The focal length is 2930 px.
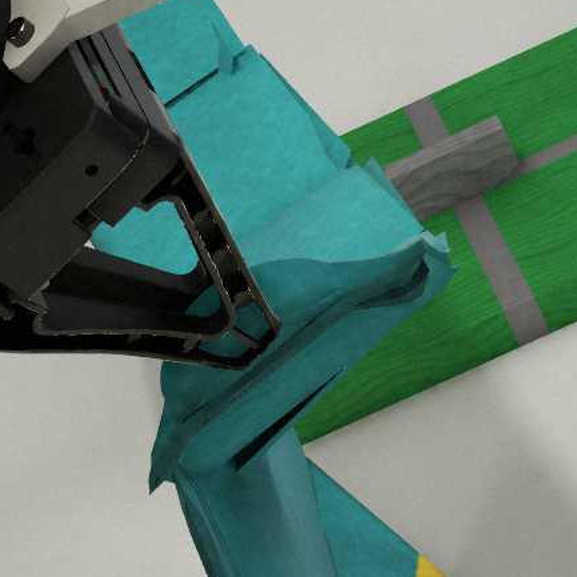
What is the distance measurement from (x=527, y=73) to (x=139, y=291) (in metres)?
0.78

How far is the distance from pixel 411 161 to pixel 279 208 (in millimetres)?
447

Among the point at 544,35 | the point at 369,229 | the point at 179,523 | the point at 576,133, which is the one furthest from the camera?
the point at 544,35

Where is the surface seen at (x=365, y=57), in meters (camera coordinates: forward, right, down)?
(1.527, 0.040, -0.120)

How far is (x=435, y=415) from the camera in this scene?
1.22 meters

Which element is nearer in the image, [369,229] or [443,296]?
[369,229]

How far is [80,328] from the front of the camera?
1.989 feet

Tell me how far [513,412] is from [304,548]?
12.90 inches

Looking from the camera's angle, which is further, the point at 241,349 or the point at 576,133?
the point at 576,133

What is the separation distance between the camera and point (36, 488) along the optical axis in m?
1.30

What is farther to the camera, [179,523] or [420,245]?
[179,523]

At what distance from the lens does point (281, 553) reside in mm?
775

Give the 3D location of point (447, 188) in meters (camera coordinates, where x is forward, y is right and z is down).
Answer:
(1.310, 0.071, -0.045)

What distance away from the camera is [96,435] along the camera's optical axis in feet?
4.32

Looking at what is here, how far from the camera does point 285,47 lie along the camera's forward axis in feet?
5.18

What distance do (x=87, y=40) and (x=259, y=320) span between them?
0.286ft

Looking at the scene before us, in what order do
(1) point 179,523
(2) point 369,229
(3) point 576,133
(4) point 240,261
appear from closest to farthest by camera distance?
(4) point 240,261 < (2) point 369,229 < (1) point 179,523 < (3) point 576,133

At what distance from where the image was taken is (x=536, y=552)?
1.11 metres

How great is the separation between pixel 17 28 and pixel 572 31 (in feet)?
2.86

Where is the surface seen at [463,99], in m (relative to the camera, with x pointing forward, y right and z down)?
(1.398, 0.083, -0.090)

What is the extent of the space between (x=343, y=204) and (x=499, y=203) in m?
0.47

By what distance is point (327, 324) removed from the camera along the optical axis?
0.64m

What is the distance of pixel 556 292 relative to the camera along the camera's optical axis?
122.6 centimetres
